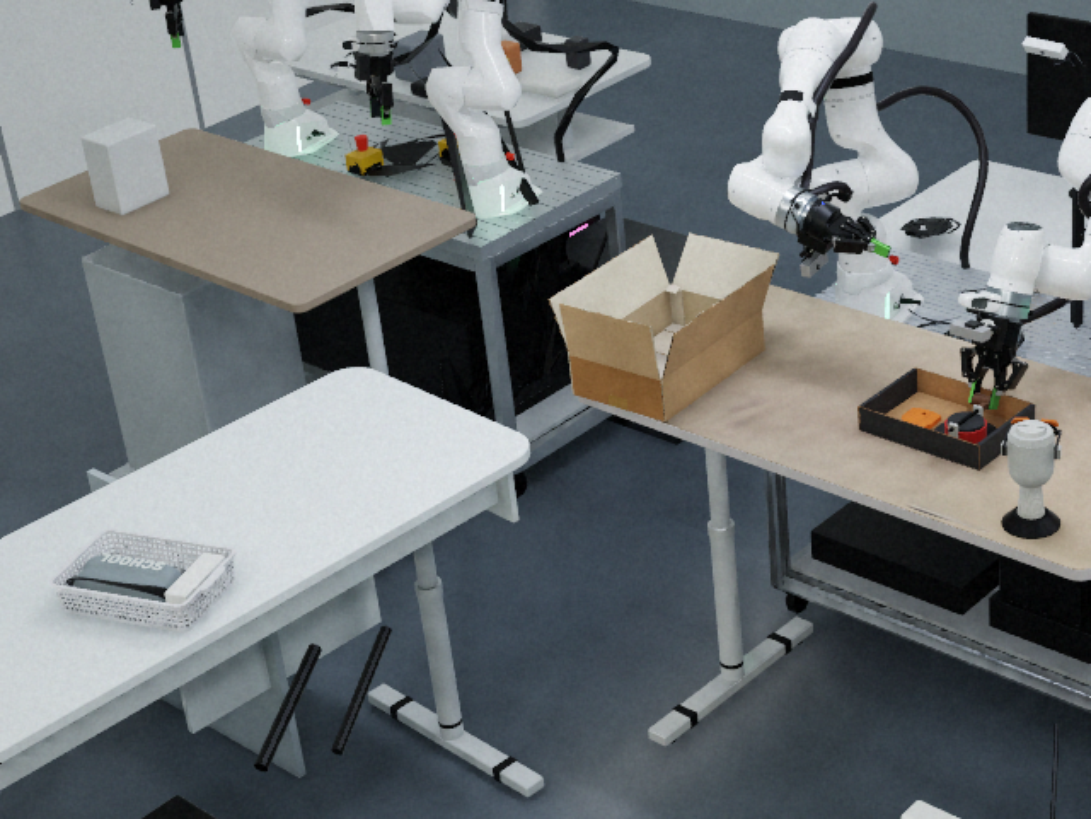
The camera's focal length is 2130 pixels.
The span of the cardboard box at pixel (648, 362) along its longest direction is 0.5m.
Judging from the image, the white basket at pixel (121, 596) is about 0.3m long.
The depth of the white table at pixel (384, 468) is 4.3m.
